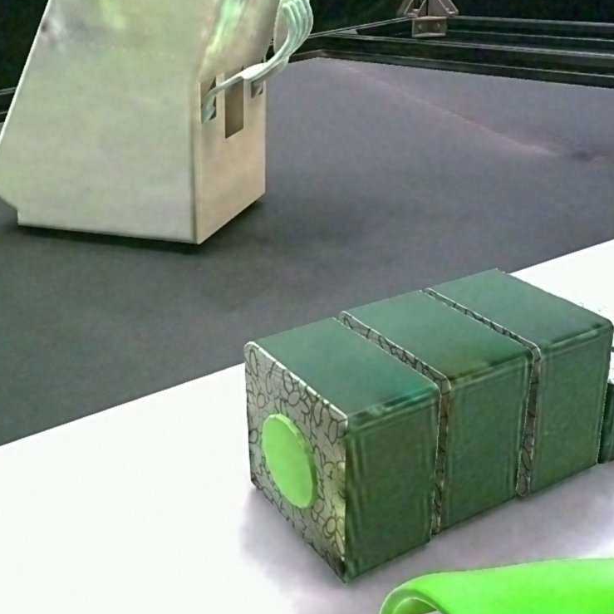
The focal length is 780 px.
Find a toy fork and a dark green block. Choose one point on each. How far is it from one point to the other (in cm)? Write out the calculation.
Toy fork: at (302, 28), depth ≈ 27.7 cm
Dark green block: at (327, 392), depth ≈ 14.1 cm
Difference across the image ≈ 11.4 cm
Depth difference = 27.7 - 14.1 = 13.6 cm
Distance = √(difference across the image² + depth difference²) = √(11.4² + 13.6²) = 17.7 cm
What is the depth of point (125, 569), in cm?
15.6
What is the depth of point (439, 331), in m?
0.160
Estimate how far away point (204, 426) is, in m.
0.199
